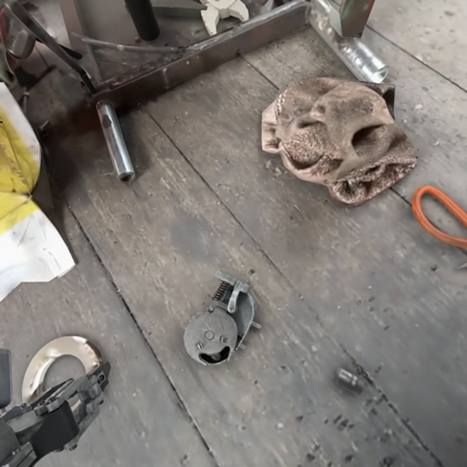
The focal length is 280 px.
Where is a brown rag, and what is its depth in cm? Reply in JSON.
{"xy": [352, 142], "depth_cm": 33.5}
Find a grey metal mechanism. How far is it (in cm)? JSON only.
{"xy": [228, 329], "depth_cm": 29.8}
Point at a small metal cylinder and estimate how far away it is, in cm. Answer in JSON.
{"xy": [348, 380], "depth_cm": 28.8}
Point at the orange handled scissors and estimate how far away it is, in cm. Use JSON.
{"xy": [459, 215], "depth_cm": 33.5}
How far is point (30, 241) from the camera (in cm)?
40.6
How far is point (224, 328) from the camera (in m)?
0.299
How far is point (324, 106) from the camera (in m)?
0.342
